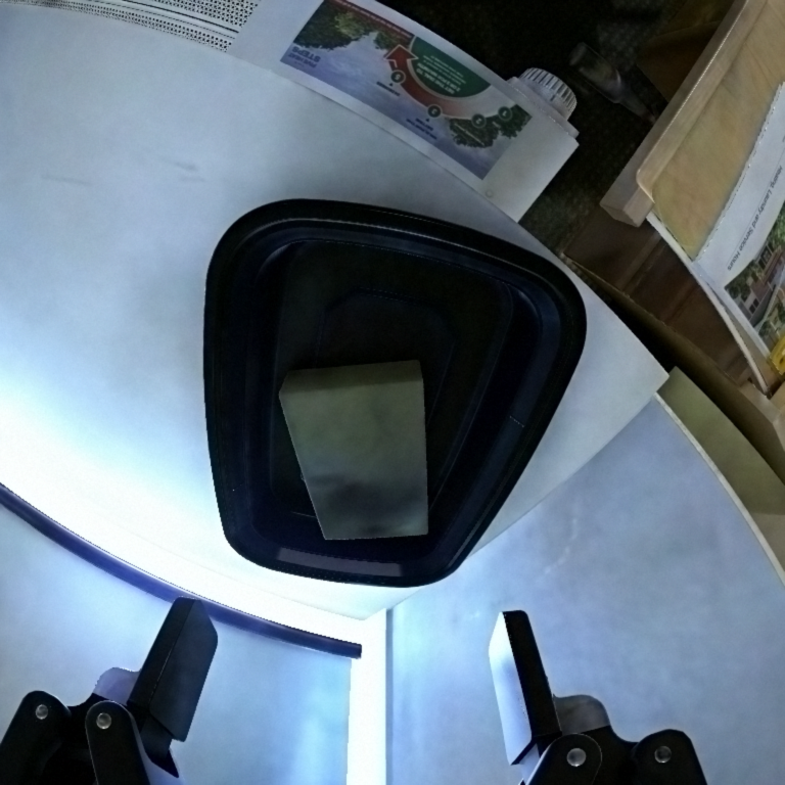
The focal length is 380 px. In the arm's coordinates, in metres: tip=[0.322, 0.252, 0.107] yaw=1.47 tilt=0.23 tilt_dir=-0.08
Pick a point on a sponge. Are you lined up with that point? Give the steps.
Sponge: at (380, 477)
Spot straight below the gripper: (364, 411)
Offset right in the picture ≈ 0.006 m
Offset up in the picture ≈ -0.044 m
Picture right, in the arm's axes = (cos(yaw), sin(yaw)) = (cos(1.47), sin(1.47)) = (0.101, 0.995)
Picture up, in the arm's axes = (-sin(yaw), cos(yaw)) = (-0.995, 0.101)
Move = offset right · picture right + offset up · picture up = 0.006 · (0.101, 0.995) + (-0.044) · (-0.995, 0.101) = (0.044, 0.002) m
Target = tip + move = (0.322, 0.252) + (0.044, 0.002) = (0.366, 0.254) m
Length of the move = √(0.044² + 0.002²) = 0.044 m
Lined up (within 0.02 m)? 0.044 ≥ 0.02, so no
